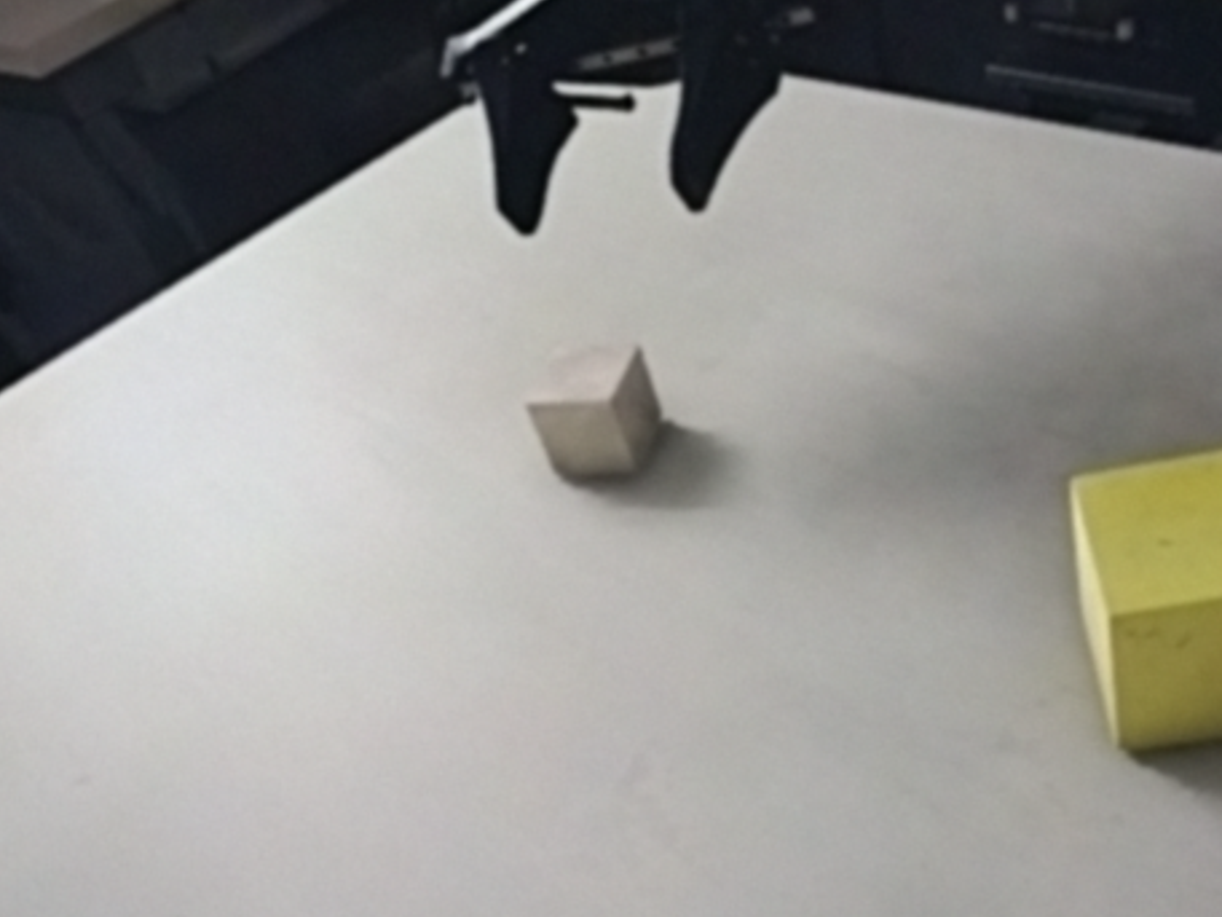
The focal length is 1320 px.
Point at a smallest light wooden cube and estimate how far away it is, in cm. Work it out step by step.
Location: (582, 392)
Edges: (593, 346), (593, 474)
Size in the image = 474 − 346 = 128 px
Physical size ≈ 5.4 cm
Distance = focal length × physical size ÷ size in the image = 1320 × 5.4 ÷ 128 = 55.7 cm
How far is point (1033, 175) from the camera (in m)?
0.647
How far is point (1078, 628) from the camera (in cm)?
44.0
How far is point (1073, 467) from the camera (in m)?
0.495
